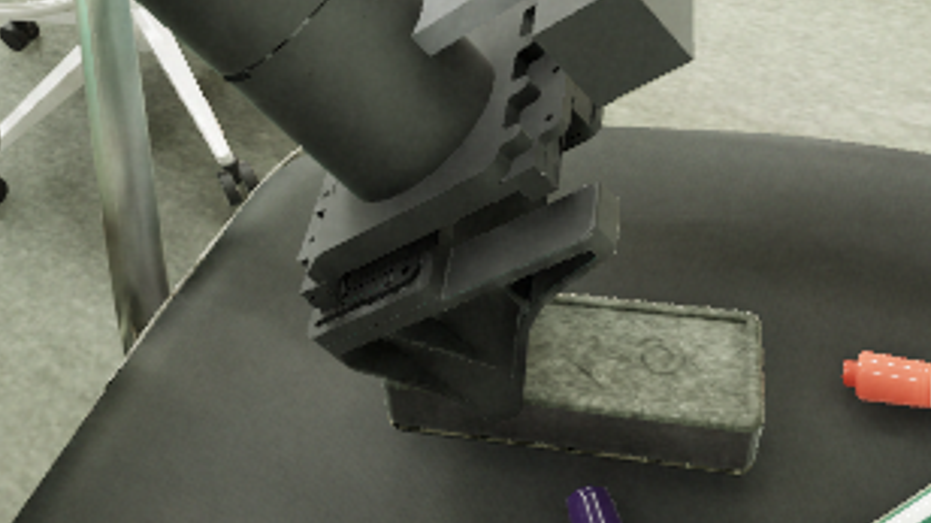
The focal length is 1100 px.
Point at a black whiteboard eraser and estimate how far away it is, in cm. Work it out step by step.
Location: (642, 355)
Endpoints: (566, 453), (585, 296)
Size in the image = √((585 − 566)² + (453 − 296)²) = 158 px
Actual size ≈ 5.5 cm
Depth = focal length × actual size / size in the image = 1100 × 5.5 / 158 = 38.3 cm
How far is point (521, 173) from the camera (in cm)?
28.3
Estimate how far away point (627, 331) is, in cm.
38.5
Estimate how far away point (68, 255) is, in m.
1.64
